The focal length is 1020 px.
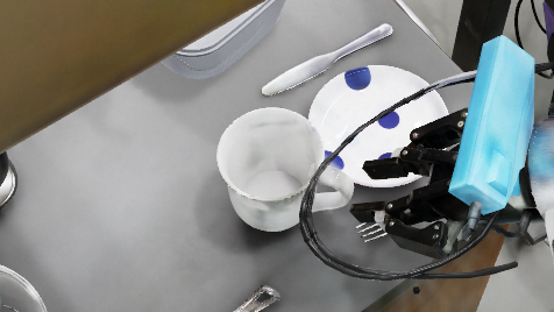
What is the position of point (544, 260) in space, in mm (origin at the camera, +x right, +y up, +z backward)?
(497, -194, -1870)

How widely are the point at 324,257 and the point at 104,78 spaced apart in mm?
309

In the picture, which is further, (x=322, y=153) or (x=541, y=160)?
(x=322, y=153)

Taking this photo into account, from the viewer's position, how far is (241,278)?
0.929m

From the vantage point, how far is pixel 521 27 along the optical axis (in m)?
2.145

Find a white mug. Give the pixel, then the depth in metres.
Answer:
[249,151], 0.942 metres

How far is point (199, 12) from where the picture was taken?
16.53 inches

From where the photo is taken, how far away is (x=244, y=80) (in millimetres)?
1040

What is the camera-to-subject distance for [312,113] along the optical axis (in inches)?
39.15

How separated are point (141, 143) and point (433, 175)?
1.028 ft

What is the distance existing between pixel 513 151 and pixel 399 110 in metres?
0.300

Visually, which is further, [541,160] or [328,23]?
[328,23]

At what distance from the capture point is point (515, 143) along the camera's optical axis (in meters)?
0.722

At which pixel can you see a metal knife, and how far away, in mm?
(278, 83), 1034 mm

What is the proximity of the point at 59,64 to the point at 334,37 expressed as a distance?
0.697 meters

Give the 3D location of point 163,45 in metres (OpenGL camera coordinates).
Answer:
(-0.046, 0.045, -0.421)

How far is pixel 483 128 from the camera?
70.8 centimetres

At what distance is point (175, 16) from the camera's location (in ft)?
1.351
